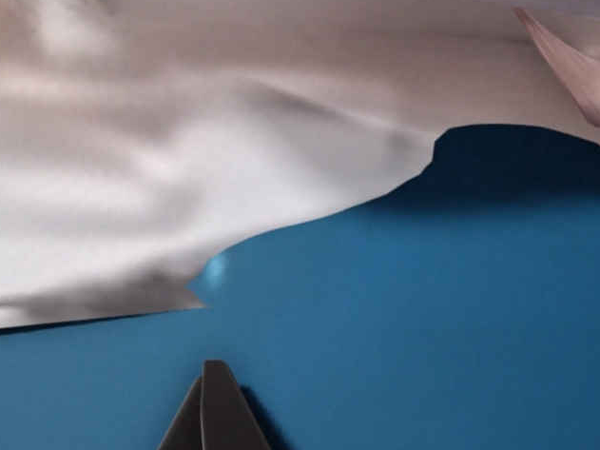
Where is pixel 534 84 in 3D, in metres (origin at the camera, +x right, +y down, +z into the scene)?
(0.042, -0.026, 0.143)

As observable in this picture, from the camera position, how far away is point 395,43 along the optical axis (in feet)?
0.47

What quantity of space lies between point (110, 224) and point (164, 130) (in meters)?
0.02

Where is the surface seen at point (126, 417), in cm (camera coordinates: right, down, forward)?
(-2.7, 3.0, 11.8)

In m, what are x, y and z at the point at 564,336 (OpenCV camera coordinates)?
(0.043, 0.018, 0.130)

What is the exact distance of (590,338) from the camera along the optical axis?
13.1 cm

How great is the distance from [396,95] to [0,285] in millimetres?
76

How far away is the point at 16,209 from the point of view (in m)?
0.12

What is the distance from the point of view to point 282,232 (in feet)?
0.43

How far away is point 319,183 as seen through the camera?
0.434 feet

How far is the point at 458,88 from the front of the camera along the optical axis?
14.2 centimetres

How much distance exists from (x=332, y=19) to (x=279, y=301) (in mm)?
53

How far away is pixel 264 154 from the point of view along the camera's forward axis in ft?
0.43

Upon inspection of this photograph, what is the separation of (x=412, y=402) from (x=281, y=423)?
2.1 cm

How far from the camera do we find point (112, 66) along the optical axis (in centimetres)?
13.1

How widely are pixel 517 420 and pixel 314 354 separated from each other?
3.4 centimetres

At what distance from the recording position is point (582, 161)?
0.464ft
